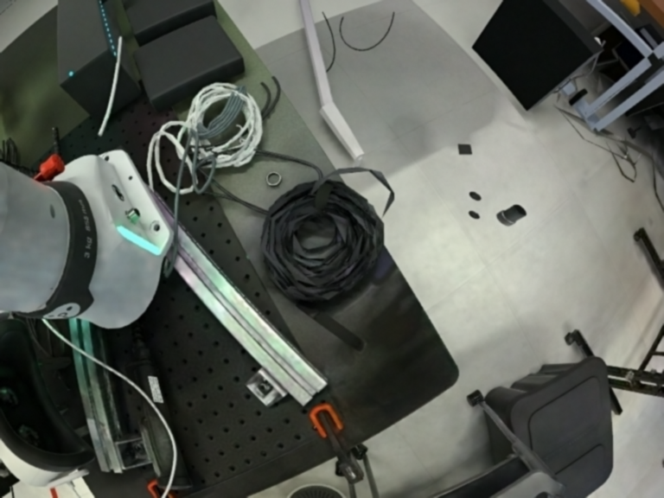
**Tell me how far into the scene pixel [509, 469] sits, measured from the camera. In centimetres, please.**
64.3

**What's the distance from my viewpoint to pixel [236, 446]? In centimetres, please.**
36.9

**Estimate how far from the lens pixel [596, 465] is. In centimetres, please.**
77.1

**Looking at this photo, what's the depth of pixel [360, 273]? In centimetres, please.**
38.5

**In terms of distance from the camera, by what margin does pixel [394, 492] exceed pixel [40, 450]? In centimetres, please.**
81.2

